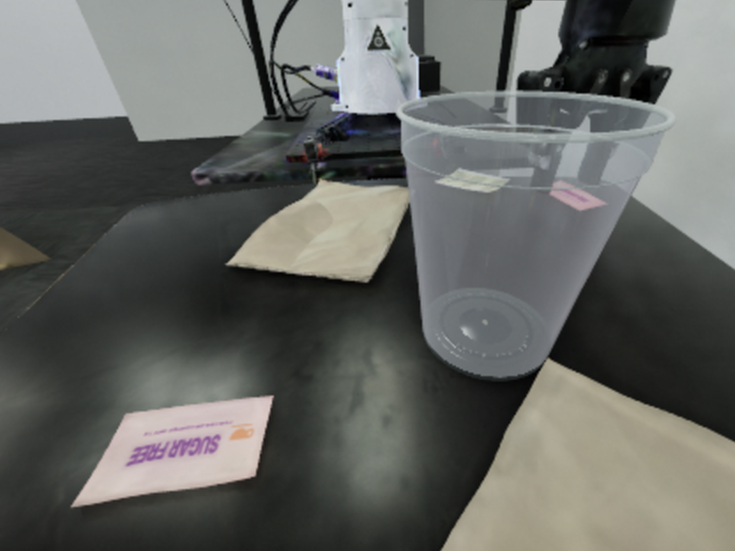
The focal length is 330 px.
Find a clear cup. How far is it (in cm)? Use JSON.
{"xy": [499, 246], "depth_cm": 11.0}
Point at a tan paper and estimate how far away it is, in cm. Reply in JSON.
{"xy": [280, 246], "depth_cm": 25.6}
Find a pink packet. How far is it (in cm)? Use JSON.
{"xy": [234, 449], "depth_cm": 13.0}
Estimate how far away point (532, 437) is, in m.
0.13
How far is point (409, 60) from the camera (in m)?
0.59
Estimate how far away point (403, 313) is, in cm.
19.8
